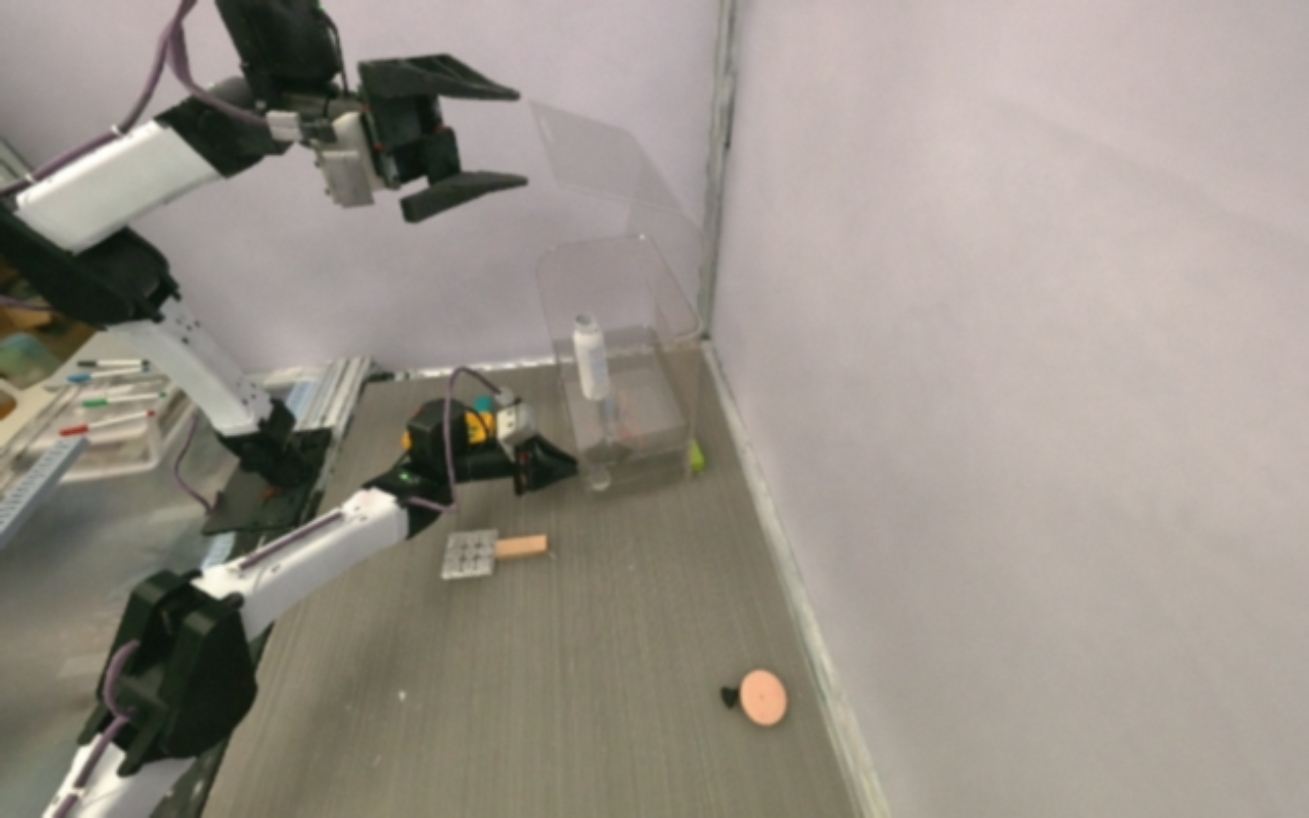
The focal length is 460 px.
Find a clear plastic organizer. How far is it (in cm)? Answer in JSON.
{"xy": [653, 420], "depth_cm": 61.9}
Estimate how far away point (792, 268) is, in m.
0.59
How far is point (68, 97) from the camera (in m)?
0.63
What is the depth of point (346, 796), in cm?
50.9
